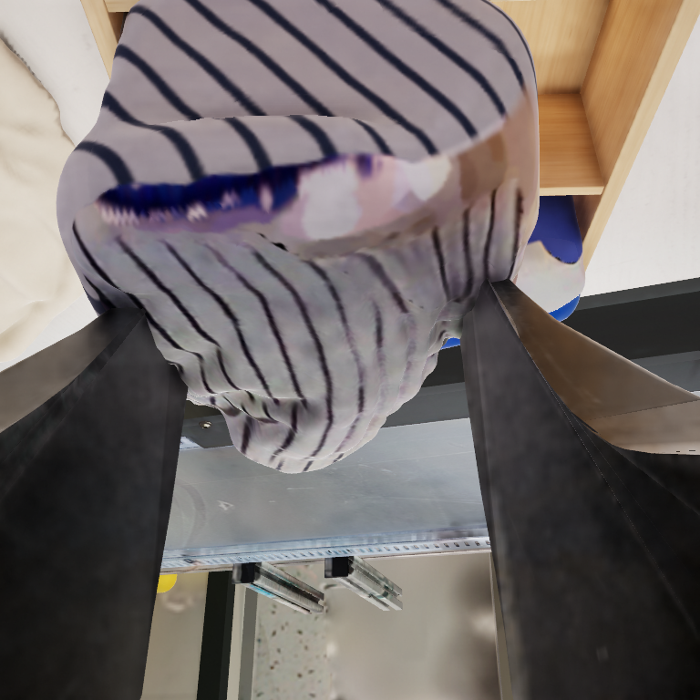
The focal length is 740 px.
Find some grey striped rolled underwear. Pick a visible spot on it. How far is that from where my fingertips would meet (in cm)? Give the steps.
Where the fingertips would meet: at (327, 256), depth ~ 14.2 cm
Grey striped rolled underwear: at (293, 284), depth ~ 11.6 cm
Ahead = object depth - fingertip depth = 11.6 - 14.2 = -2.6 cm
Right of the fingertips ~ -0.5 cm
Down from the fingertips ~ 0.8 cm
Total distance = sqrt(ahead**2 + right**2 + down**2) = sqrt((-2.6)**2 + (-0.5)**2 + 0.8**2) = 2.8 cm
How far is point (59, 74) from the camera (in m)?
0.276
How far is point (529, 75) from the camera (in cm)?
12.1
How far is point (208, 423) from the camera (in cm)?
55.3
